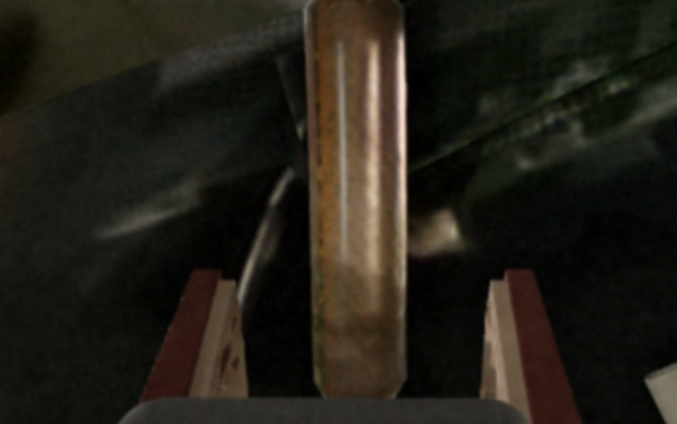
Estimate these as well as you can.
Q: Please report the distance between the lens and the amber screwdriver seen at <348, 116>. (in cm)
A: I'd estimate 13.7 cm.
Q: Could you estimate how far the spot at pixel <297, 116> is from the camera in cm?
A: Roughly 15.1 cm from the viewpoint.
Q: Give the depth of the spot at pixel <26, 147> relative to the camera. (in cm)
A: Depth: 18.5 cm.
